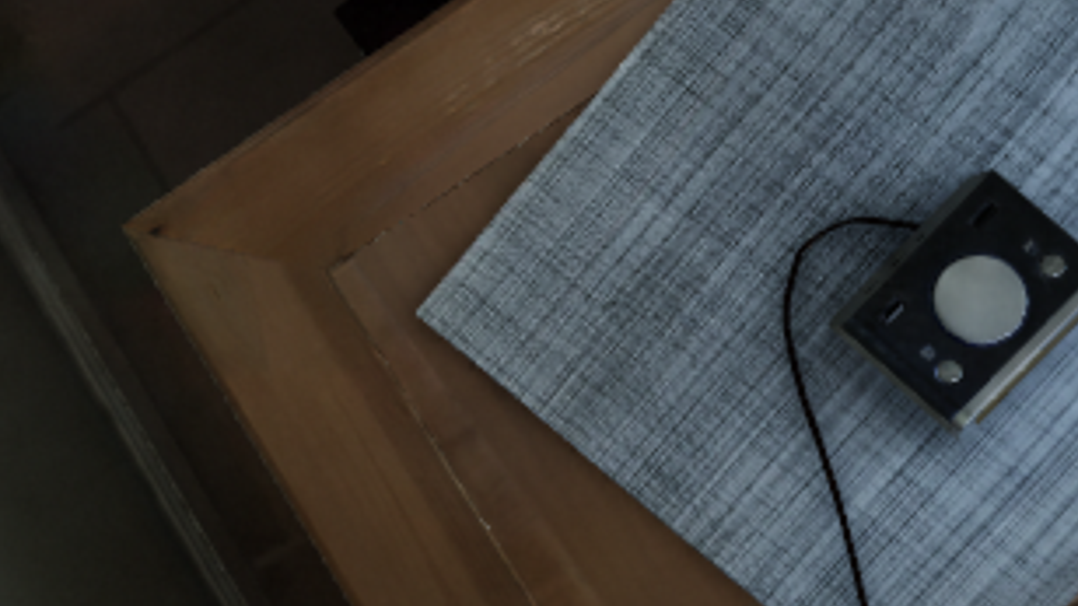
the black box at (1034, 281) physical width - 4.0 inches
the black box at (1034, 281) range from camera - 27.7 inches
